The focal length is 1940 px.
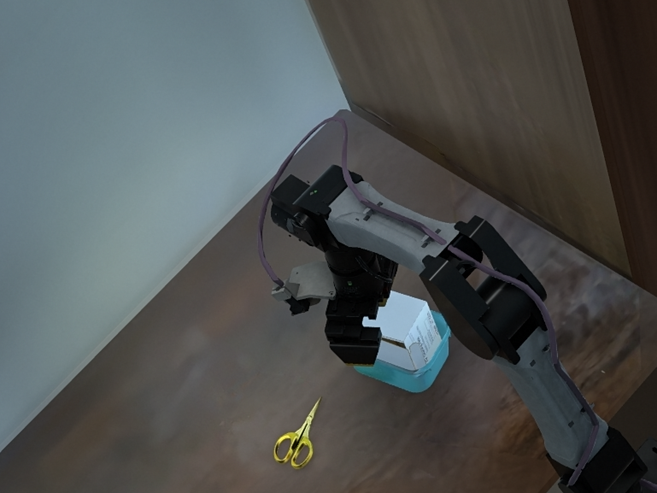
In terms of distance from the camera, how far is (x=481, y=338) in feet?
6.62

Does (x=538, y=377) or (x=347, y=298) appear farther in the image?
(x=347, y=298)

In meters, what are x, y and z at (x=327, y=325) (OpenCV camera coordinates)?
(-0.001, 0.093, 2.297)

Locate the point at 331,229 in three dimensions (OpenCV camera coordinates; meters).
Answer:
(0.004, -0.019, 2.153)

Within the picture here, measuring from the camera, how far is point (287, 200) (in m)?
2.25

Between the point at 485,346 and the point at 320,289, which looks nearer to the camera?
the point at 485,346

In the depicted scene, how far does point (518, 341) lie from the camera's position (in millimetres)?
2060

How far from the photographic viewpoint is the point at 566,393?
211.3 cm

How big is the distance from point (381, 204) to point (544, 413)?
29.0 centimetres

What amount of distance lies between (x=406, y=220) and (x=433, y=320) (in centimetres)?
40.9

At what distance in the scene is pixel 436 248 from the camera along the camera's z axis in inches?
79.84

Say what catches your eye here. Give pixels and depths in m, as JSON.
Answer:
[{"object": "yellow handled scissors", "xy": [297, 446], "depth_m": 2.454}]

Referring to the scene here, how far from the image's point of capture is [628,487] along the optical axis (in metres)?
2.21

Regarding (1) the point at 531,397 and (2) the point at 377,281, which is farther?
(2) the point at 377,281

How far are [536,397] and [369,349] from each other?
26.2 centimetres

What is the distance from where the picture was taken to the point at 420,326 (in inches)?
95.10

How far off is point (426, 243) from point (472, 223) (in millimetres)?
53

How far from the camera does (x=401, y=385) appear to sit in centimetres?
245.7
